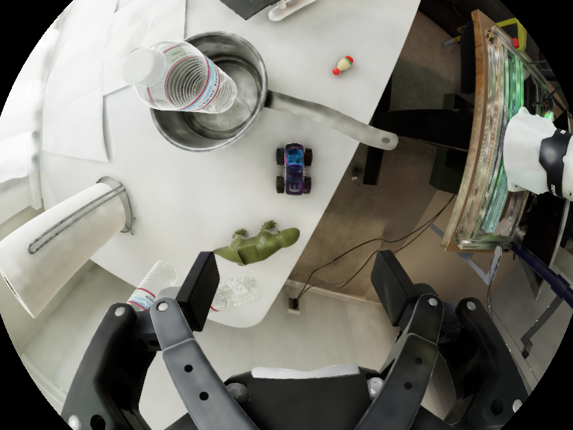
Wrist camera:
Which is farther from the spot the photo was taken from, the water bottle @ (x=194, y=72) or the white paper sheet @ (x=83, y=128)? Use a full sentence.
Of the water bottle @ (x=194, y=72) and the white paper sheet @ (x=83, y=128), the one with the larger depth is the white paper sheet.
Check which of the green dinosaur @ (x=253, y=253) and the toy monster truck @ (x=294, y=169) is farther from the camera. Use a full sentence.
Of the green dinosaur @ (x=253, y=253) and the toy monster truck @ (x=294, y=169), the camera is farther from the green dinosaur.
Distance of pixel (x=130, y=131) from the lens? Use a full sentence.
Along the camera's viewing axis, pixel (x=130, y=131) is 0.28 m out.
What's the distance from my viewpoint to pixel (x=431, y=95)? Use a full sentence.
The distance between the lens and pixel (x=431, y=95) is 0.85 m.
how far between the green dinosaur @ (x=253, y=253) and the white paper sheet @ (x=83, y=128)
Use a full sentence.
The vector from the green dinosaur @ (x=253, y=253) to the white paper sheet @ (x=83, y=128) has a length of 0.45 m.
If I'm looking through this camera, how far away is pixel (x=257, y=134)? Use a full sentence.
The camera depth at pixel (x=257, y=134) is 0.30 m.
